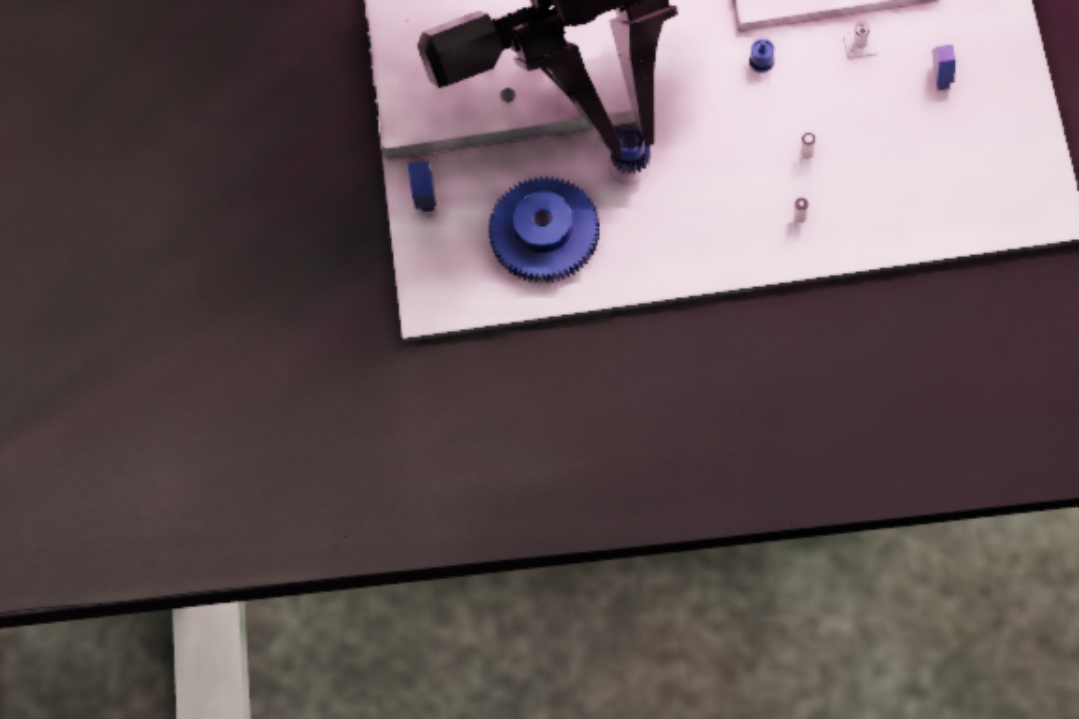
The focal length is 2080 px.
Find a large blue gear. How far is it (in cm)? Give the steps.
Location: (521, 220)
Opposite edges: (489, 229), (598, 229)
Size in the image = 598 − 489 = 109 px
Physical size ≈ 6.2 cm
Depth = focal length × physical size / size in the image = 2080 × 6.2 / 109 = 118.3 cm
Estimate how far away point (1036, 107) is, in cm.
117.6
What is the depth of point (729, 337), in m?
1.153
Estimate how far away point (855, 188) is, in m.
1.170
